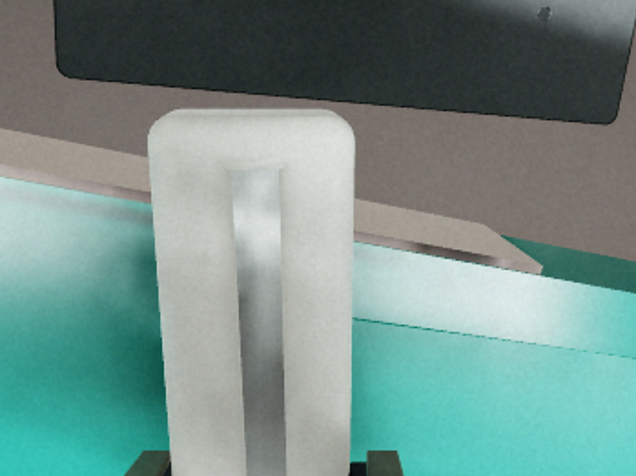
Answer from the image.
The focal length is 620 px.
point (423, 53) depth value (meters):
0.538
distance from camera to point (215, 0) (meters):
0.513
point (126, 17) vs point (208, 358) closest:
point (208, 358)
